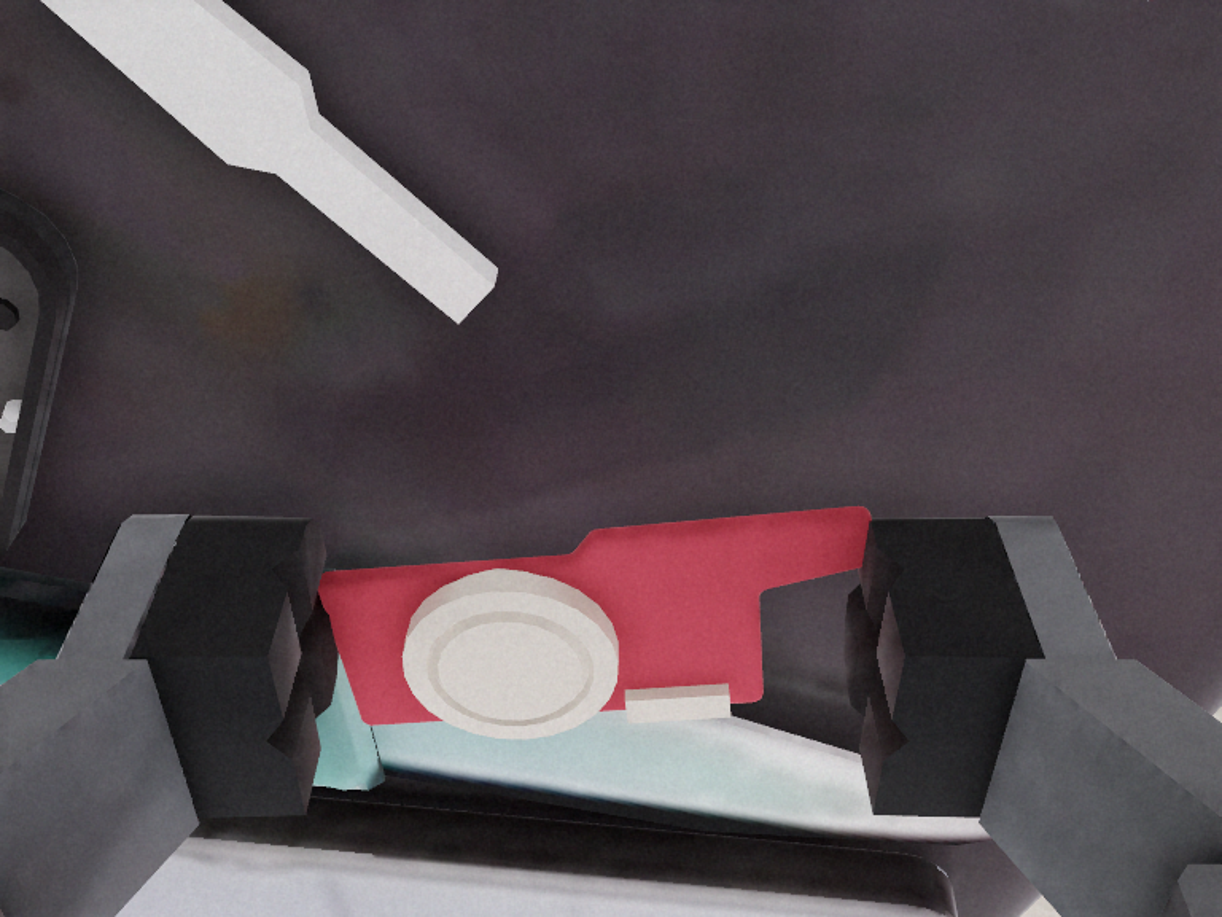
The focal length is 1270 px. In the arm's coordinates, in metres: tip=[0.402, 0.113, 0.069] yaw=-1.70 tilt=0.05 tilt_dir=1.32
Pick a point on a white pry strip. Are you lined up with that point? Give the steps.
White pry strip: at (218, 94)
Spot straight below the gripper: (603, 424)
Gap right in the image ~ -0.030 m
Gap up in the image ~ 0.034 m
Image right, in the arm's axes = (cos(yaw), sin(yaw)) = (cos(-1.70), sin(-1.70)) = (-0.129, -0.992)
Image up, in the arm's axes = (-sin(yaw), cos(yaw)) = (0.992, -0.129)
Move = gap right * image right + gap up * image up = -0.030 * (-0.129, -0.992) + 0.034 * (0.992, -0.129) = (0.038, 0.025) m
Target = tip + move = (0.402, 0.113) + (0.038, 0.025) = (0.440, 0.138) m
Length of the move = sqrt(0.038**2 + 0.025**2) = 0.045 m
Lined up (within 0.02 m)? 0.045 >= 0.02, so no
